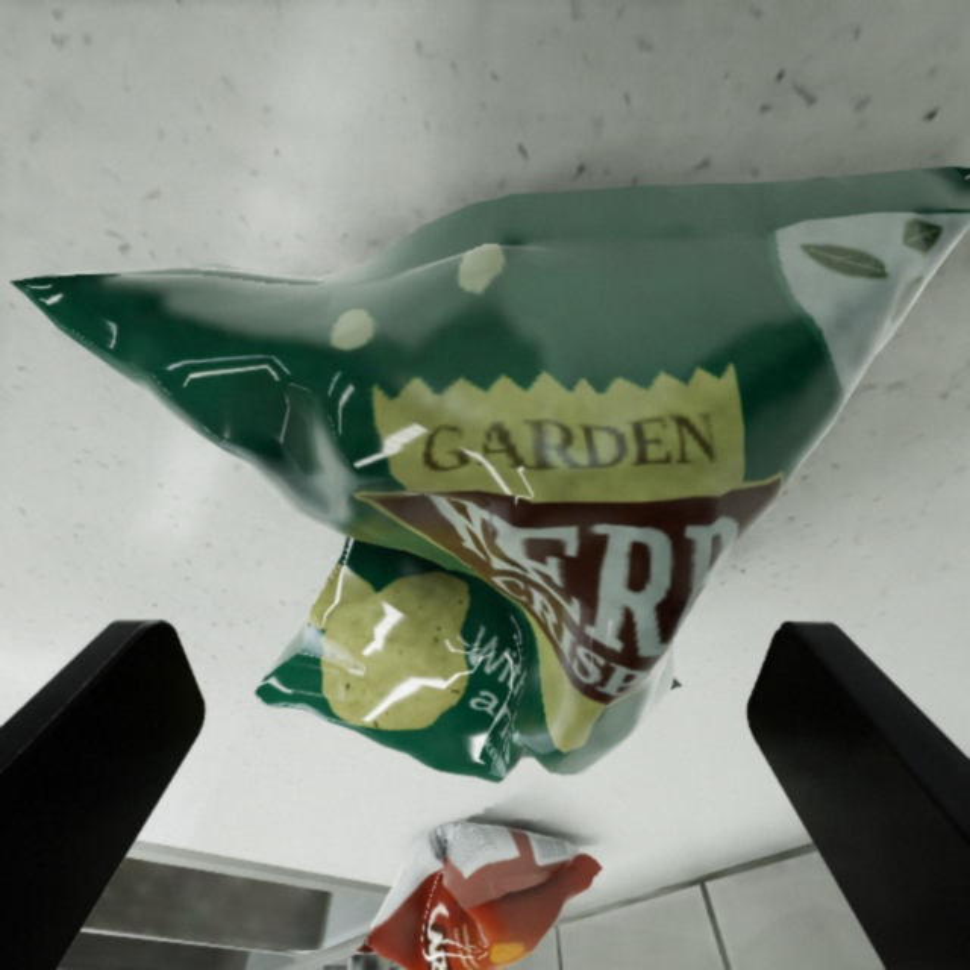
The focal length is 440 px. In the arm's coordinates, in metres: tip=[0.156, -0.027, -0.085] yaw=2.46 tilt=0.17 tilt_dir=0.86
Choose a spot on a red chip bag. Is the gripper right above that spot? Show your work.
Red chip bag: pixel (438, 901)
Where the gripper would land: (476, 573)
Gap right in the image ≈ -0.030 m
Gap up in the image ≈ -0.350 m
Image right, in the arm's axes = (cos(yaw), sin(yaw)) = (cos(2.46), sin(2.46)) = (-0.777, 0.630)
Image up, in the arm's axes = (-sin(yaw), cos(yaw)) = (-0.630, -0.777)
Move = gap right · image right + gap up · image up = -0.030 · (-0.777, 0.630) + (-0.350) · (-0.630, -0.777) = (0.244, 0.253) m
Goal = tip + move = (0.156, -0.027) + (0.244, 0.253) = (0.400, 0.226) m
Length of the move = √(0.244² + 0.253²) = 0.351 m
Lined up (within 0.02 m)? 0.351 ≥ 0.02, so no
